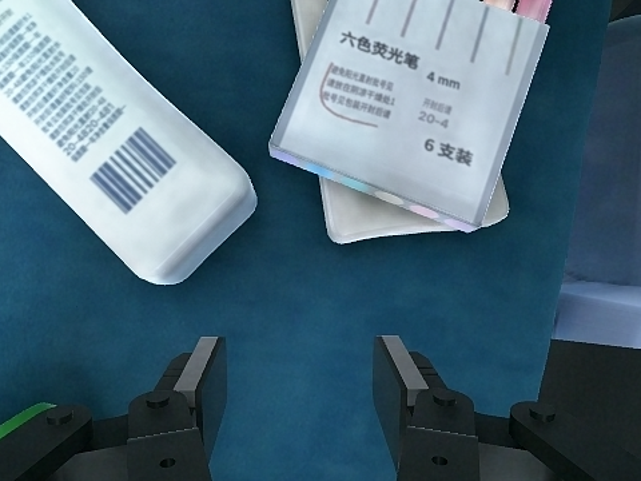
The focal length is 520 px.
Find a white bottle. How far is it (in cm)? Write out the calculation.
Pixel: (102, 173)
Edge pixels: (29, 164), (129, 64)
Size in the image = sqrt((129 - 29)**2 + (164 - 64)**2) = 141 px
Real size ~ 5.7 cm
Depth = focal length * real size / size in the image = 520 * 5.7 / 141 = 21.0 cm
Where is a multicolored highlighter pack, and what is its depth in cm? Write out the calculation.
Pixel: (437, 116)
Edge pixels: (308, 47), (517, 119)
Size in the image = sqrt((517 - 308)**2 + (119 - 47)**2) = 221 px
Real size ~ 9.4 cm
Depth = focal length * real size / size in the image = 520 * 9.4 / 221 = 22.1 cm
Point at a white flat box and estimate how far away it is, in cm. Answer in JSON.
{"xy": [385, 219], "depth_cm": 22.7}
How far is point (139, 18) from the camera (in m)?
0.260
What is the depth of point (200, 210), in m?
0.204
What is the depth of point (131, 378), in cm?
23.7
